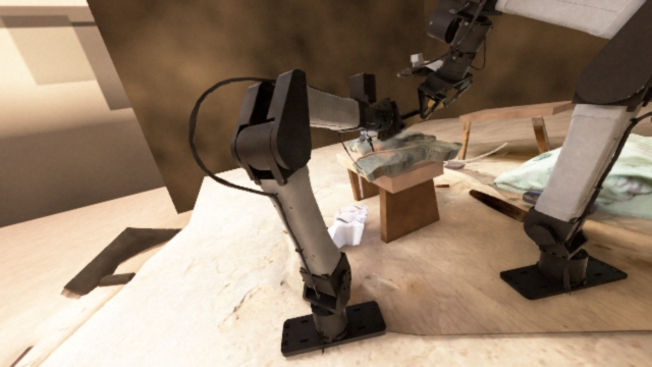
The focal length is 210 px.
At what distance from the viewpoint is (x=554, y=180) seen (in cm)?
38.1

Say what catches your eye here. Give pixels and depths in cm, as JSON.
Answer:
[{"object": "white cloth", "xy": [352, 230], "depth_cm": 62.3}, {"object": "blue-green cloth", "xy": [451, 150], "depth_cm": 52.5}, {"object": "dark brown stick", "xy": [494, 203], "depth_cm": 70.1}]

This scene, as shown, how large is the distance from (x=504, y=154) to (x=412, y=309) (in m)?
1.266

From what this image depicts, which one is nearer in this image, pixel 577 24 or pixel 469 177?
pixel 577 24

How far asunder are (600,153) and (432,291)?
0.359 m

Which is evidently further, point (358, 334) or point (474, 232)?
point (474, 232)

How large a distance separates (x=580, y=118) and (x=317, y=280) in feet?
1.597

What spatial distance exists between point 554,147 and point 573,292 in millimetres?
1215

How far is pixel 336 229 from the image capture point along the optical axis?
2.046ft

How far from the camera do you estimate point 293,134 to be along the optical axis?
261mm

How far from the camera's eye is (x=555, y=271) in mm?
413

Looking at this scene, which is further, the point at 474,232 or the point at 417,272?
the point at 474,232

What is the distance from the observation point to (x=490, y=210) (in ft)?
2.337

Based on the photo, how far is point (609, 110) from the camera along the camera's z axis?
0.301 meters

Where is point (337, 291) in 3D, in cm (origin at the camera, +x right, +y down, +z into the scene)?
(2.0, 18.6, 37.2)

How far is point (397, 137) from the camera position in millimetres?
733

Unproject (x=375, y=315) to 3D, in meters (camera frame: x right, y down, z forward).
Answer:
(0.097, 0.260, 0.424)

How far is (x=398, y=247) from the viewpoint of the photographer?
62.2 centimetres
